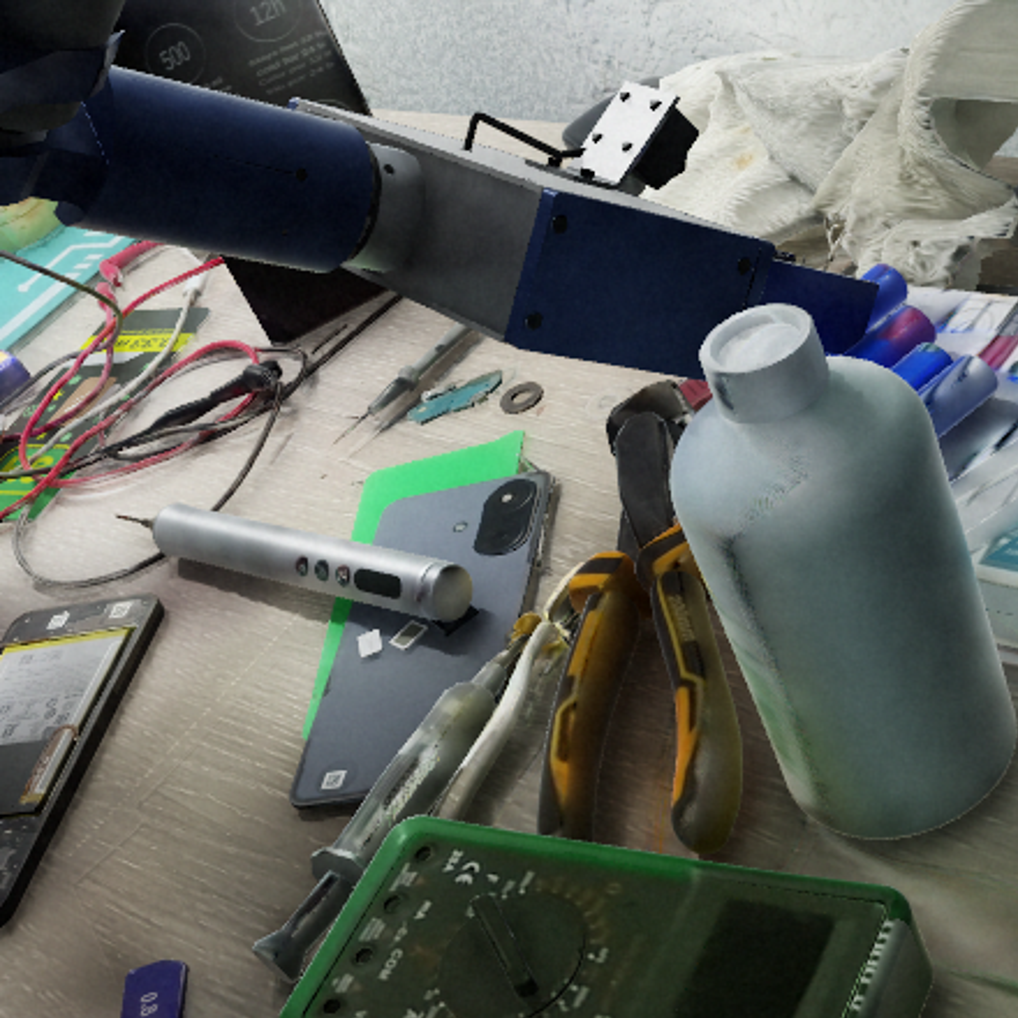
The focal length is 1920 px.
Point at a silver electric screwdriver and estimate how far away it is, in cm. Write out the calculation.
Location: (329, 558)
Edges: (287, 582), (300, 529)
Span in the image = √((300 - 287)² + (582 - 529)²) = 55 px
True span ≈ 2.1 cm
Distance from the camera = focal length · true span / span in the image = 1920 · 2.1 / 55 = 73.3 cm
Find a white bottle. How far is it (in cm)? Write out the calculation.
Location: (836, 528)
Edges: (731, 647), (971, 559)
Span in the image = √((971 - 731)² + (647 - 559)²) = 256 px
True span ≈ 6.8 cm
Distance from the camera = focal length · true span / span in the image = 1920 · 6.8 / 256 = 51.0 cm
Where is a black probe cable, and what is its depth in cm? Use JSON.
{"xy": [253, 382], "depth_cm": 86.1}
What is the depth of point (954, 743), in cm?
52.8
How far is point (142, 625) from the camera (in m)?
0.757
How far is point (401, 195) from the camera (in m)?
0.552
